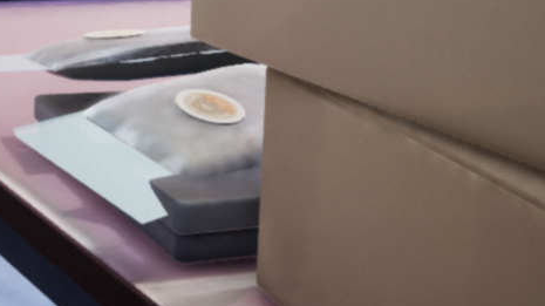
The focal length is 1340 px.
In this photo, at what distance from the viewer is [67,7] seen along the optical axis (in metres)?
1.244

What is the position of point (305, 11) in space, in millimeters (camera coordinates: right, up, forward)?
(12, 50, 475)

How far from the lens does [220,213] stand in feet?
1.854

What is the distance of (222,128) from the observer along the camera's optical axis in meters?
0.628

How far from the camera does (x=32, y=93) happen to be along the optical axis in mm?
881

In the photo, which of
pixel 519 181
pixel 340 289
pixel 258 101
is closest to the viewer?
pixel 519 181

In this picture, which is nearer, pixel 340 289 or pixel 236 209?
pixel 340 289

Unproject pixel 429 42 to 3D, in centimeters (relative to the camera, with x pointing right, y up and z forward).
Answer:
(4.8, 3.4, 41.3)

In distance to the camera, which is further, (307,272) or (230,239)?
(230,239)

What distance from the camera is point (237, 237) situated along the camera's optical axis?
0.574 metres

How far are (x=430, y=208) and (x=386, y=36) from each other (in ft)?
0.211

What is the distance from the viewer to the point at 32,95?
0.874 metres

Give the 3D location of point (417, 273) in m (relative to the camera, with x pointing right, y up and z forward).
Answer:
(0.044, -0.037, 0.409)

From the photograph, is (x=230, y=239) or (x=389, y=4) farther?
(x=230, y=239)

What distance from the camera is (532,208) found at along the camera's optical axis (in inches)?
13.75

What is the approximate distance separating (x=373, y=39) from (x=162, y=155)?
0.622 ft

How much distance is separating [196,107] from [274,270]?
0.445ft

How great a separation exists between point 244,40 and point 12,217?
0.208 metres

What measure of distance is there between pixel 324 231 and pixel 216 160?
0.459 feet

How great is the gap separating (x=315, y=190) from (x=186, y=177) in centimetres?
12.5

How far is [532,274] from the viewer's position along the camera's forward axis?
34.8cm

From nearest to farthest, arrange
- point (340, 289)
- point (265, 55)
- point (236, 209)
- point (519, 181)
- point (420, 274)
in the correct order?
point (519, 181)
point (420, 274)
point (340, 289)
point (265, 55)
point (236, 209)

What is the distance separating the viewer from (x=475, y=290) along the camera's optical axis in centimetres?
37.6
